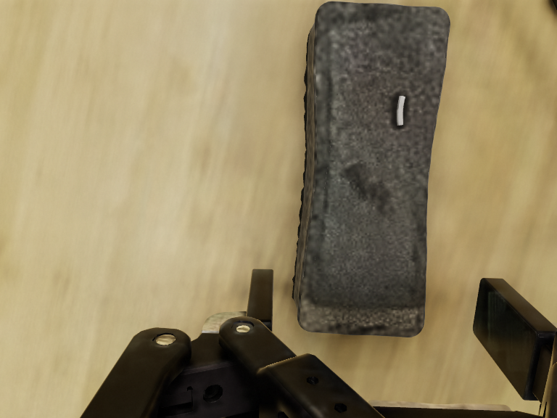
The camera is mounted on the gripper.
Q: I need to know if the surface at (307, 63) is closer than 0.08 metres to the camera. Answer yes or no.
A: no
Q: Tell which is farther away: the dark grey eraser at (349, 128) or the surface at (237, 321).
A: the dark grey eraser at (349, 128)
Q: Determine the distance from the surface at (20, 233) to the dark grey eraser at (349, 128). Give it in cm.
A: approx. 15.1 centimetres
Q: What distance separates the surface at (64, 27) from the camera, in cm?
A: approx. 20.1 centimetres
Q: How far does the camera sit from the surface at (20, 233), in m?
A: approx. 0.211 metres
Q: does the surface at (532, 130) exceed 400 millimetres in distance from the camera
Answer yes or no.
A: no
